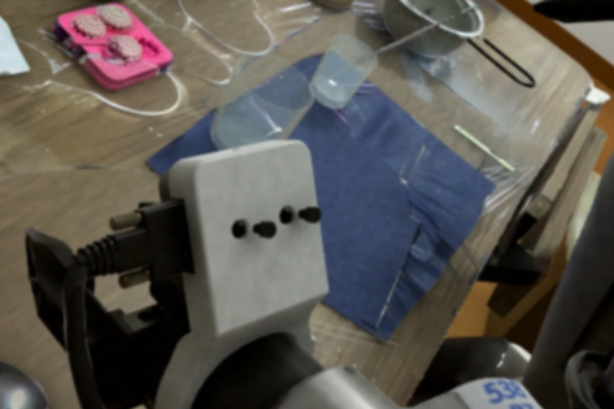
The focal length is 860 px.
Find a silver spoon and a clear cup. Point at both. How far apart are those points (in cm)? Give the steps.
Silver spoon: at (20, 408), depth ≈ 48.9 cm
Clear cup: at (340, 72), depth ≈ 84.2 cm
Difference across the image ≈ 28.7 cm
Depth difference = 84.2 − 48.9 = 35.3 cm
Total distance = √(difference across the image² + depth difference²) = √(28.7² + 35.3²) = 45.5 cm
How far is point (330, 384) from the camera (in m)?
0.274
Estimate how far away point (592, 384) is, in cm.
51.2
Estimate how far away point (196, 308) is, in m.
0.275
